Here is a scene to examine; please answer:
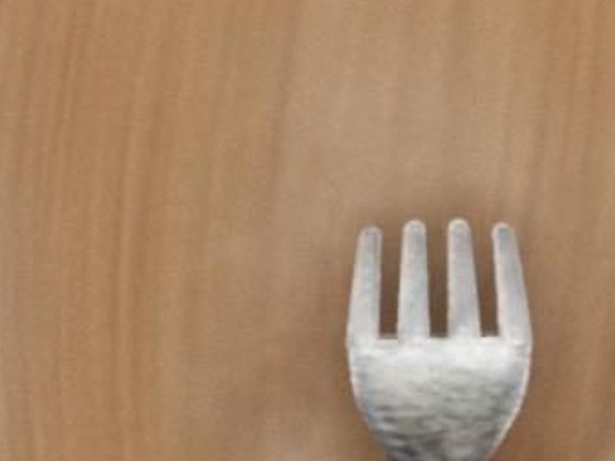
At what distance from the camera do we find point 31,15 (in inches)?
4.31

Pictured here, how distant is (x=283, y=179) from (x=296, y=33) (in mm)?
24

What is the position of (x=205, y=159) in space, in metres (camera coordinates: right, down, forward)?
(-0.017, -0.012, 0.102)

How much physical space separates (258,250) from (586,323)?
5.4 centimetres

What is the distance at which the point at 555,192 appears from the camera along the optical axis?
0.089 m

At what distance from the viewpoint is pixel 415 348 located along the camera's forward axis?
0.070 m

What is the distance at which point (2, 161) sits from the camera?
0.113 meters

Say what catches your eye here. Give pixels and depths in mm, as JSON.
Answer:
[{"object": "grey fork", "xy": [438, 432], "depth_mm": 70}]

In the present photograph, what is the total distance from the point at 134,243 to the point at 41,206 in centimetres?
2.2

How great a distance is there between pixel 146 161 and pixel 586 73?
73 millimetres

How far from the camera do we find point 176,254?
0.105 metres

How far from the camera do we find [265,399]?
10.3 cm

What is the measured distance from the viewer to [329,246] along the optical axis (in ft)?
0.321

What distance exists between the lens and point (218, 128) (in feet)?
0.332

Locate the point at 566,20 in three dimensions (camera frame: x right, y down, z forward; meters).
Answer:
(0.039, -0.033, 0.087)
